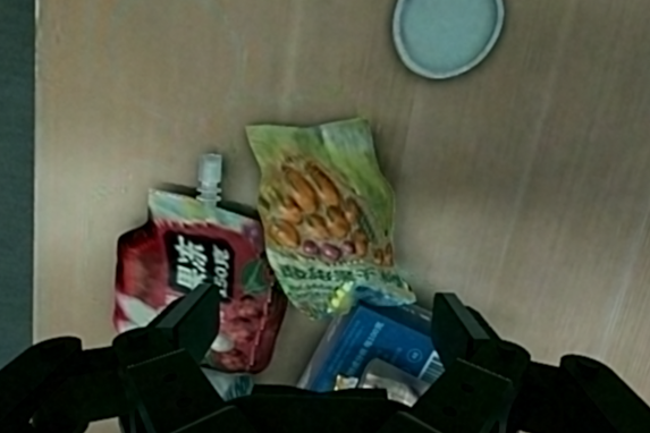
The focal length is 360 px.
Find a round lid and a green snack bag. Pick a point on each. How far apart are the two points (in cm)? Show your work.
Round lid: pixel (435, 19), depth ≈ 23.8 cm
Green snack bag: pixel (302, 192), depth ≈ 23.2 cm
Difference across the image ≈ 14.5 cm
Depth difference = 23.8 - 23.2 = 0.6 cm
Distance = sqrt(difference across the image^2 + depth difference^2) = sqrt(14.5^2 + 0.6^2) = 14.5 cm
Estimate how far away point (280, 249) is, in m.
0.230
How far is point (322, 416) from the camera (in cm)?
7.3
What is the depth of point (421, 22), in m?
0.239
